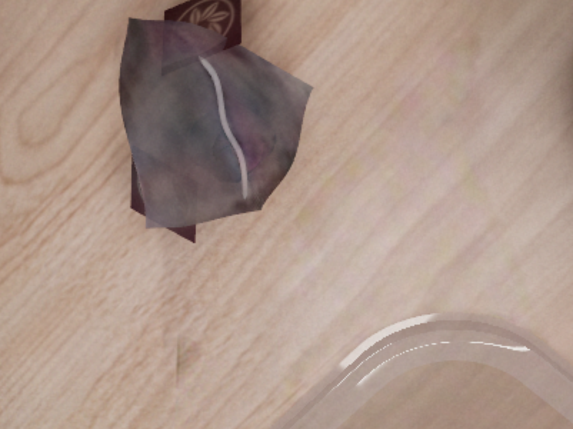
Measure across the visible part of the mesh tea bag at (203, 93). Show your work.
True size: about 5.1 cm
Edges: (173, 7), (244, 212)
Size in the image = sqrt((244 - 173)^2 + (212 - 7)^2) = 217 px
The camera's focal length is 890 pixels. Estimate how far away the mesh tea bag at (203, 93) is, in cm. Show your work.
Depth = focal length * true size / size in the image = 890 * 5.1 / 217 = 20.9 cm
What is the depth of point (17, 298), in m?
0.27
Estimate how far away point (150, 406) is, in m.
0.29
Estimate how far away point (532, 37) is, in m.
0.22
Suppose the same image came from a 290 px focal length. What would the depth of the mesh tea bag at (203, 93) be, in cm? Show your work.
Depth = focal length * true size / size in the image = 290 * 5.1 / 217 = 6.8 cm
